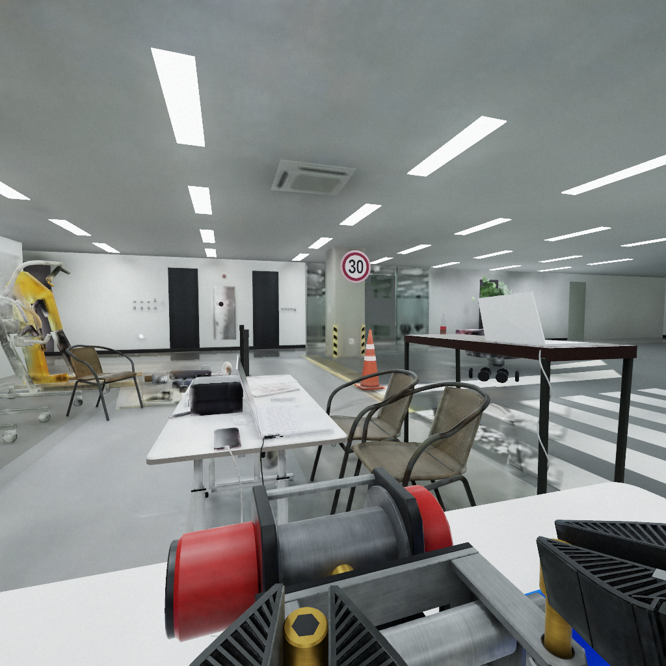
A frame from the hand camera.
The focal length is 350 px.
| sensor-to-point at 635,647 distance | 11 centimeters |
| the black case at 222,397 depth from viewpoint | 139 centimeters |
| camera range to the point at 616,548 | 14 centimeters |
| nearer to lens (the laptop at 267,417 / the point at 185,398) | The laptop at 267,417 |
